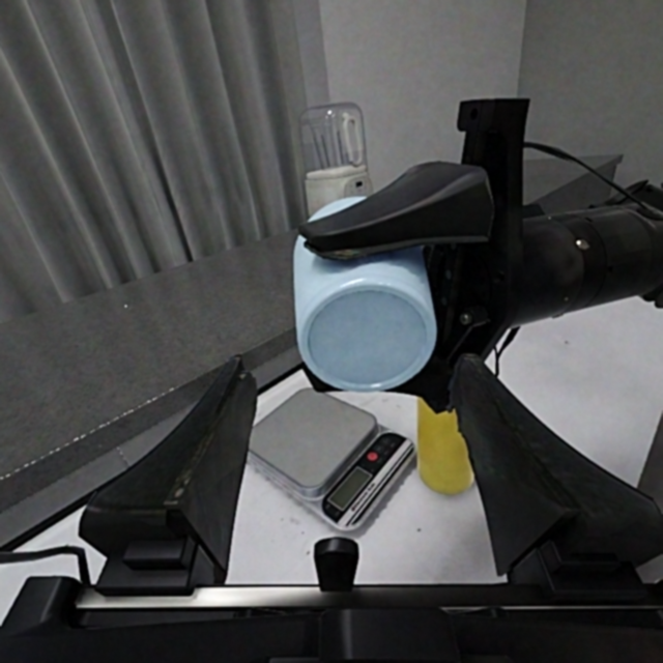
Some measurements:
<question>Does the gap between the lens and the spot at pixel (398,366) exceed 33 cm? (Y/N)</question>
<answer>N</answer>
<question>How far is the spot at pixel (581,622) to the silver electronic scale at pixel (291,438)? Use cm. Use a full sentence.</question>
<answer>A straight line from the spot at pixel (581,622) to the silver electronic scale at pixel (291,438) would be 39.4 cm long.</answer>
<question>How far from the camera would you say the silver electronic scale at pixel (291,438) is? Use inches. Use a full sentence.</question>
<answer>Looking through the camera, the silver electronic scale at pixel (291,438) is about 17.8 in away.</answer>
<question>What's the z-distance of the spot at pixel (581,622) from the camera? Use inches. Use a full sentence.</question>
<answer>The distance between the lens and the spot at pixel (581,622) is 3.2 in.</answer>
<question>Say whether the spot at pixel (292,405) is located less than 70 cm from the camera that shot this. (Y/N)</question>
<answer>Y</answer>
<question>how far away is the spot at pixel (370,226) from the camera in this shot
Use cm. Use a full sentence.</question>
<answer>The z-distance from the camera to the spot at pixel (370,226) is 13.1 cm.</answer>
